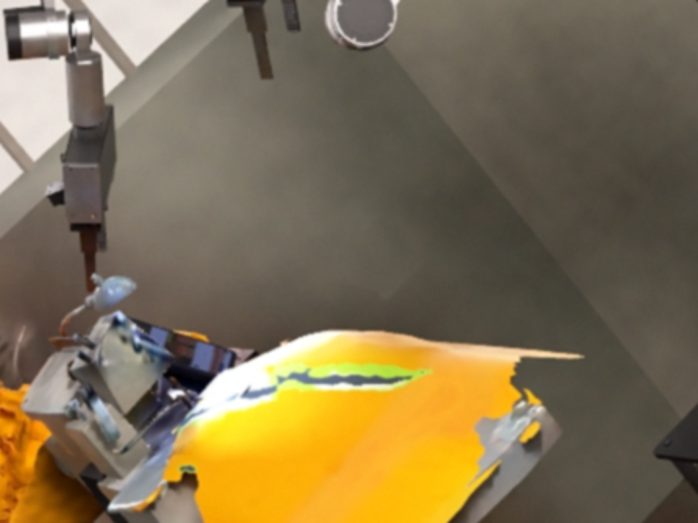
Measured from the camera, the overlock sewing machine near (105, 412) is three hundred ninety-three centimetres away.
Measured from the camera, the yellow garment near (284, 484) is three hundred seventy-seven centimetres away.
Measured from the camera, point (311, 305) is four hundred eighty-five centimetres away.
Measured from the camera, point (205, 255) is four hundred seventy-nine centimetres away.
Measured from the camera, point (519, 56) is four hundred ninety-seven centimetres away.
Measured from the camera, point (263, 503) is three hundred seventy-six centimetres away.
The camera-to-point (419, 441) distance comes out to three hundred sixty-seven centimetres.
